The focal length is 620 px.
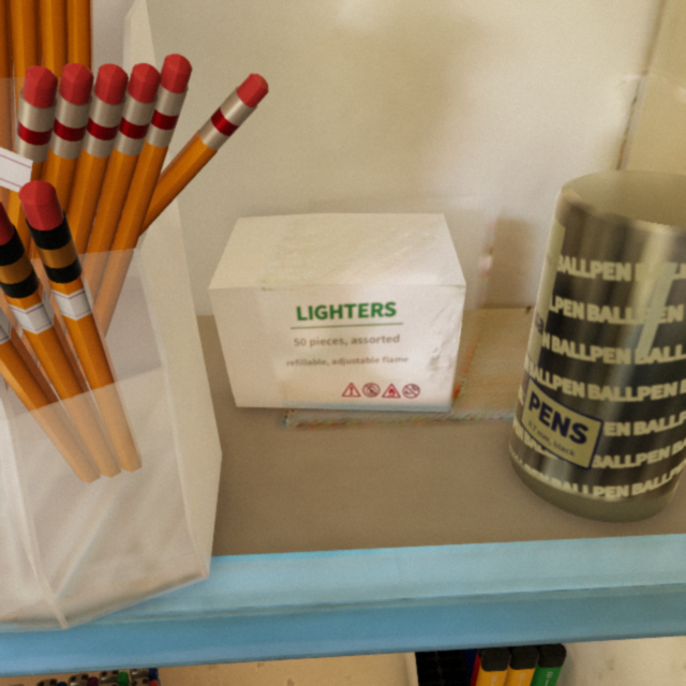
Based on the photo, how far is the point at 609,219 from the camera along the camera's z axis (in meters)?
0.25

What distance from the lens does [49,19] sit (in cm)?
17.9

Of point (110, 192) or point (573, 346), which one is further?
point (573, 346)

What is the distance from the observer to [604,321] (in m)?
0.26

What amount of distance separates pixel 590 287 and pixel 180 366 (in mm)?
170

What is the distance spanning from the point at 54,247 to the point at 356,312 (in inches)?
8.25

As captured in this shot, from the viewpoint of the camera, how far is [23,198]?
14.1 cm

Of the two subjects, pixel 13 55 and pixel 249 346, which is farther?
pixel 249 346

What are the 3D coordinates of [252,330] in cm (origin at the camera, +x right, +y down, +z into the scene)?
(-5.1, -0.7, 35.5)

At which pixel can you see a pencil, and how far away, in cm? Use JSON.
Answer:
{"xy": [130, 129], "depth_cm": 15.5}

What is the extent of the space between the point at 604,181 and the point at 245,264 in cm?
19.5

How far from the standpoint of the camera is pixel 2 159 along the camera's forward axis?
152 mm

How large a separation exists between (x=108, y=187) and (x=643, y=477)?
262mm

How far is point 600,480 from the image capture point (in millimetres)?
299

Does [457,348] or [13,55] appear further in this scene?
[457,348]

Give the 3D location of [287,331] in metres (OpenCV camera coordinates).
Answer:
(-0.031, -0.006, 0.355)

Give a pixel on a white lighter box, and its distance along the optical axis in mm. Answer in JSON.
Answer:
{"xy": [281, 319], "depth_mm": 351}

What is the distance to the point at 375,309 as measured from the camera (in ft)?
1.14

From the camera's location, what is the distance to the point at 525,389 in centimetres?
32.0
